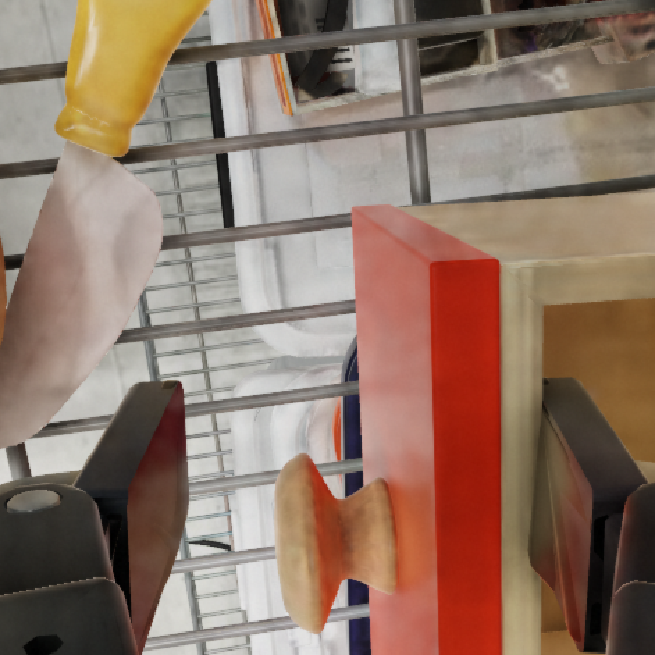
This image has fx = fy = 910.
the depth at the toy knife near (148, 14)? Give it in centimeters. 18.2 cm
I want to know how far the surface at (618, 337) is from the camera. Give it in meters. 0.209 m
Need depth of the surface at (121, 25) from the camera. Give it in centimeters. 18.2 cm
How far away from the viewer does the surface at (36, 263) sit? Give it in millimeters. 199 mm
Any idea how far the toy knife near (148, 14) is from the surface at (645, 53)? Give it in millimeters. 459 mm
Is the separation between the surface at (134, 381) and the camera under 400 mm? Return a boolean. false
